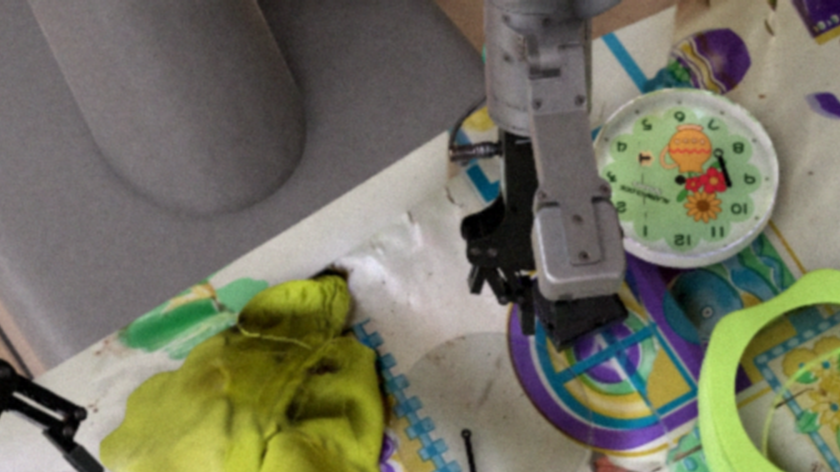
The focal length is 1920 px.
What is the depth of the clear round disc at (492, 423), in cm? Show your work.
True size ≈ 12.2 cm
Edges: (392, 423), (591, 423)
Size in the image = 591 − 392 = 199 px
Distance = focal length × true size / size in the image = 1920 × 12.2 / 199 = 117.7 cm
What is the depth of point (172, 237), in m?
1.613
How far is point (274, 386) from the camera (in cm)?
115.7
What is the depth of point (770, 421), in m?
1.166
